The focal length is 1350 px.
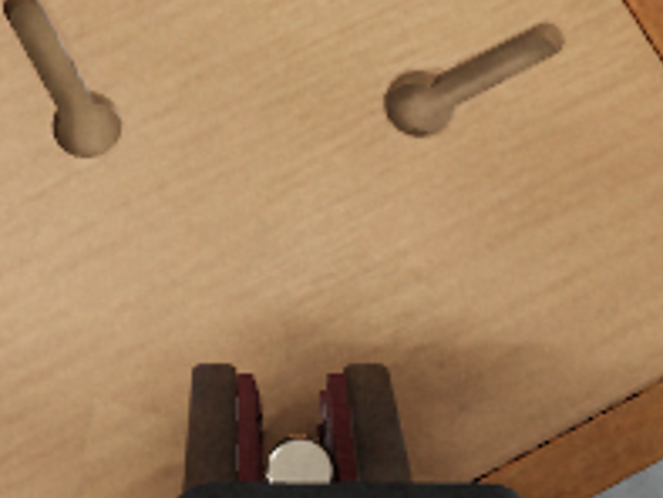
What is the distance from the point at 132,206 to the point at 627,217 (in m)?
0.069

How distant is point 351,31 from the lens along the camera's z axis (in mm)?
199

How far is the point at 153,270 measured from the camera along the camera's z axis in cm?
18.8

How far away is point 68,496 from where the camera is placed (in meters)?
0.178

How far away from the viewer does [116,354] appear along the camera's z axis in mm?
184

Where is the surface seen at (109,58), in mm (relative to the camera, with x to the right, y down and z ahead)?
(-32, -28, 196)

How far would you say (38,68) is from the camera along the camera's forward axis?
0.655ft

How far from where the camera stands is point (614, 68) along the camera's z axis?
200mm

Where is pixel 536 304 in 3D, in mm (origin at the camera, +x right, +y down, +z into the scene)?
(28, 8, 190)

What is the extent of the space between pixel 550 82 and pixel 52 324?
7.9cm

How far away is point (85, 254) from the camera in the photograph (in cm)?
18.8

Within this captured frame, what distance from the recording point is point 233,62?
19.7 centimetres

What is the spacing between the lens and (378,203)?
0.192m

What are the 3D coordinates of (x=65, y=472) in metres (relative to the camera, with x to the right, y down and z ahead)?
(-0.036, 0.030, 0.179)
